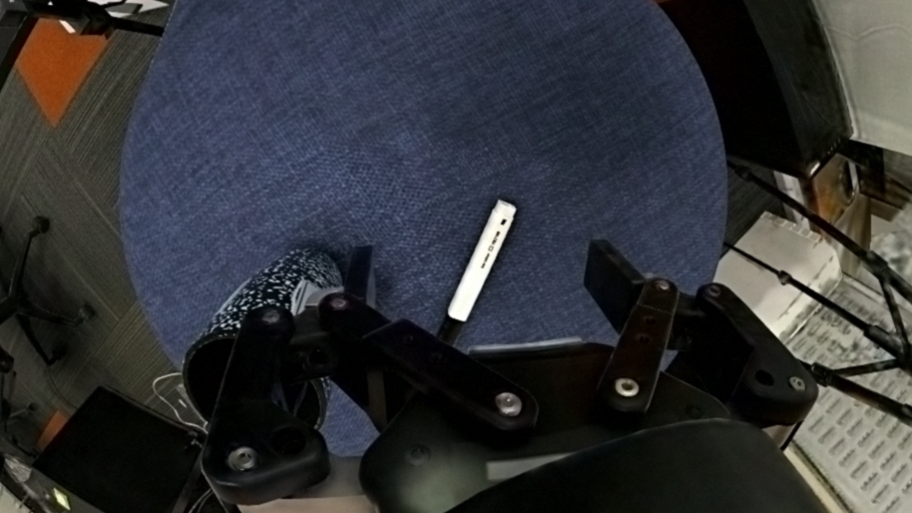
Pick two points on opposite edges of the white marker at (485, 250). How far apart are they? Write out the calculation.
True span ≈ 10.7 cm
Edges: (456, 318), (507, 203)
Apparent span = √((507 - 456)² + (318 - 203)²) = 126 px
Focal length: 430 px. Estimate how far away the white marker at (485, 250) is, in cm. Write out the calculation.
Distance = focal length · true span / apparent span = 430 · 10.7 / 126 = 36.5 cm
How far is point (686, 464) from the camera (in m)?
0.036
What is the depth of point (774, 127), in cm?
66.7
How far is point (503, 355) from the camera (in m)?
0.099
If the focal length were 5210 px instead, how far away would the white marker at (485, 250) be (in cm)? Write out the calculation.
Distance = focal length · true span / apparent span = 5210 · 10.7 / 126 = 442.4 cm
